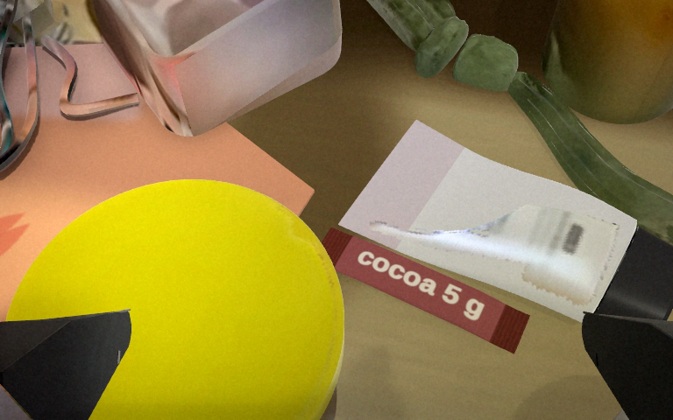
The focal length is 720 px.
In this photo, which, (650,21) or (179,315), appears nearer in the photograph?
(179,315)

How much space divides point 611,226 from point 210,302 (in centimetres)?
15.7

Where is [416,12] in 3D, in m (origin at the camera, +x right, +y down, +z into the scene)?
(0.039, -0.096, 0.350)

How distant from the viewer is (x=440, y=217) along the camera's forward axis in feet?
0.980

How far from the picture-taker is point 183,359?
194mm

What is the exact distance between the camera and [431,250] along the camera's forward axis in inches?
11.40

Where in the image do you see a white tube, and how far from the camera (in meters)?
[525,235], 0.276 meters

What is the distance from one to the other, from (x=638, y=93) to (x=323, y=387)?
0.200 meters

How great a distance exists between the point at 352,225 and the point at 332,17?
96 mm

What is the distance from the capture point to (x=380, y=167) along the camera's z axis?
31.4 centimetres

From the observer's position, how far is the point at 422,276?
28.2cm

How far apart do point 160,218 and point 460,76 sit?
0.564 ft

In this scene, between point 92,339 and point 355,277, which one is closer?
point 92,339

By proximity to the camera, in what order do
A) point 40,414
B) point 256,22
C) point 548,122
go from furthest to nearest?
point 548,122 > point 256,22 > point 40,414

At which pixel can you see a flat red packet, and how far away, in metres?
(446,302), 0.276 metres

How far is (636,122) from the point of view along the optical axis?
1.062 ft

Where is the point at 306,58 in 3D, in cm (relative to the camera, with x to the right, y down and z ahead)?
(-1.4, -6.9, 32.9)

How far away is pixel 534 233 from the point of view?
27.6 centimetres

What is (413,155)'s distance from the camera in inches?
12.48
